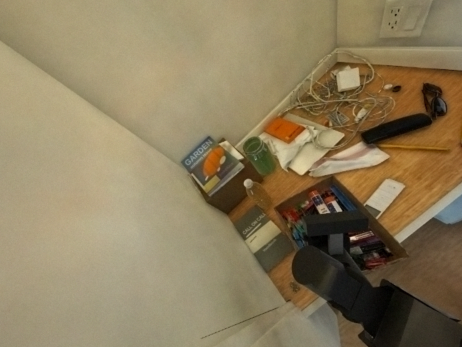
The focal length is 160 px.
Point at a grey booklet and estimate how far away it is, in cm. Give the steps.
Position in the image: (261, 232)
Endpoints: (249, 248), (276, 225)
Size in pixels = √((276 − 249)² + (248 − 225)²) = 35 px
Real size ≈ 12.8 cm
Distance = focal length × real size / size in pixels = 160 × 12.8 / 35 = 58.5 cm
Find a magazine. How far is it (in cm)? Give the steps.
Position in the image: (202, 159)
Endpoints: (195, 179), (227, 151)
Size in pixels = √((227 − 195)² + (179 − 151)²) = 43 px
Real size ≈ 16.8 cm
Distance = focal length × real size / size in pixels = 160 × 16.8 / 43 = 62.5 cm
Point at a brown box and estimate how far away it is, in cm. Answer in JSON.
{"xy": [227, 195], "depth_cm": 61.7}
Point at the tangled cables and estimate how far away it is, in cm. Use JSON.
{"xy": [326, 102], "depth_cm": 64.0}
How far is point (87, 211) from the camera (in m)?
0.187
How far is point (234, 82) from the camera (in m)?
0.602
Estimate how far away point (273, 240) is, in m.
0.544
